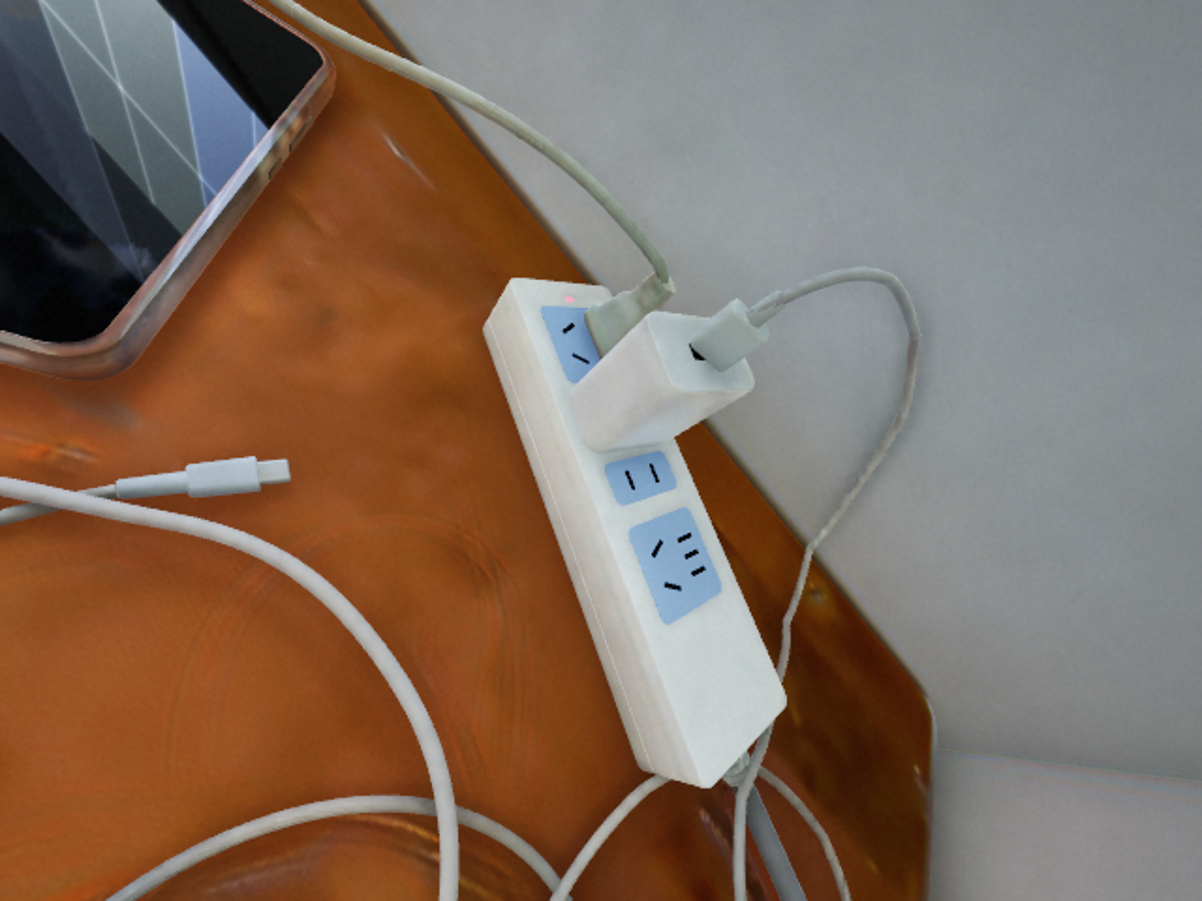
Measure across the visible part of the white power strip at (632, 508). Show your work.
Physical size ≈ 18.4 cm
Edge pixels: (551, 281), (731, 786)
Size in the image = √((731 - 551)² + (786 - 281)²) = 536 px
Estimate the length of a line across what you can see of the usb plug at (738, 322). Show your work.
Physical size ≈ 1.5 cm
Edge pixels: (725, 306), (759, 347)
Size in the image = √((759 - 725)² + (347 - 306)²) = 53 px
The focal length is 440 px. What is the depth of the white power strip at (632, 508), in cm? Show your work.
Depth = focal length × physical size / size in the image = 440 × 18.4 / 536 = 15.1 cm
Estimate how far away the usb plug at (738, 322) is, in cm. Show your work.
Depth = focal length × physical size / size in the image = 440 × 1.5 / 53 = 12.5 cm
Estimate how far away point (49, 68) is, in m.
0.122
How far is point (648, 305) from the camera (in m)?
0.152
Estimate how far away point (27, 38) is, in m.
0.122
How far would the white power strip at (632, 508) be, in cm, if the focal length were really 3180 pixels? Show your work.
Depth = focal length × physical size / size in the image = 3180 × 18.4 / 536 = 109.2 cm
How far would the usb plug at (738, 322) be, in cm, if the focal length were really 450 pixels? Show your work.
Depth = focal length × physical size / size in the image = 450 × 1.5 / 53 = 12.7 cm
